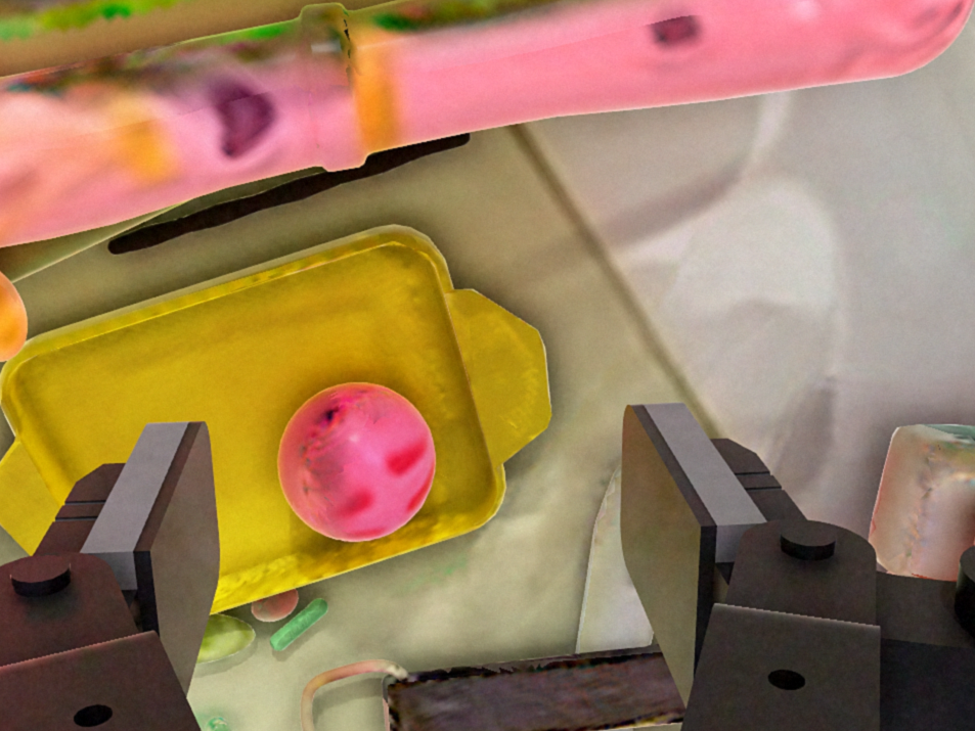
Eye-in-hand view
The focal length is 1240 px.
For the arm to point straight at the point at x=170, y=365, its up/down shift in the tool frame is 24 millimetres down.
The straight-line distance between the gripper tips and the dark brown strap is 175 millimetres.
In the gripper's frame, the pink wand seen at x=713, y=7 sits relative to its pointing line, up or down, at 55 millimetres up.
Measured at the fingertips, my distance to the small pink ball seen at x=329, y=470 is 101 millimetres.
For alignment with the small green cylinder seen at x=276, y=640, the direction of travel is left.
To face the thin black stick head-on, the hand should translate 6 millimetres to the left and 20 millimetres up.
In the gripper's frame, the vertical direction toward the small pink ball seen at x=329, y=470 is down.
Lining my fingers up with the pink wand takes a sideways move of 49 millimetres to the right.
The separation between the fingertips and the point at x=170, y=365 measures 137 millimetres.
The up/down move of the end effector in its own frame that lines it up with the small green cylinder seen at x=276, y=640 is 95 millimetres down.
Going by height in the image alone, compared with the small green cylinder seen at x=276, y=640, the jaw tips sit higher.
